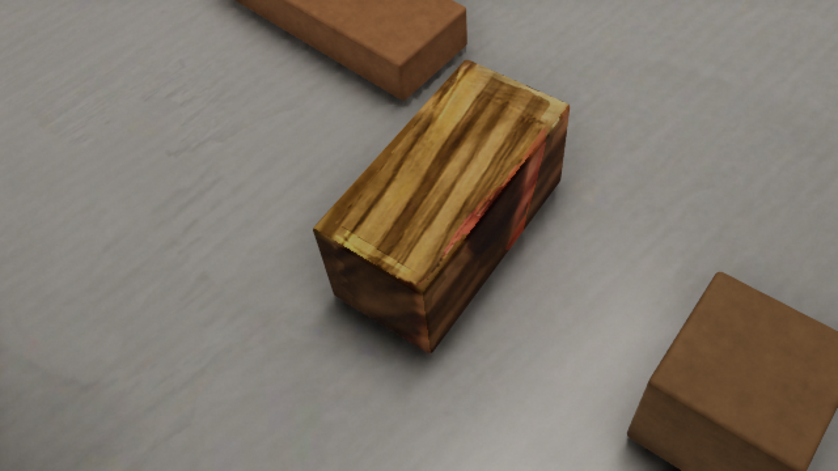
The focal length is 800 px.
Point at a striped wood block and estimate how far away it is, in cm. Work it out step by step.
Position in the image: (461, 199)
Edge pixels: (358, 309), (526, 85)
Span in pixels = √((526 - 358)² + (309 - 85)²) = 280 px
Physical span ≈ 6.5 cm
Distance = focal length × physical span / span in pixels = 800 × 6.5 / 280 = 18.6 cm
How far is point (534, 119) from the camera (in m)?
0.18
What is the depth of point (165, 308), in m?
0.19
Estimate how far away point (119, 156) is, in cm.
22.2
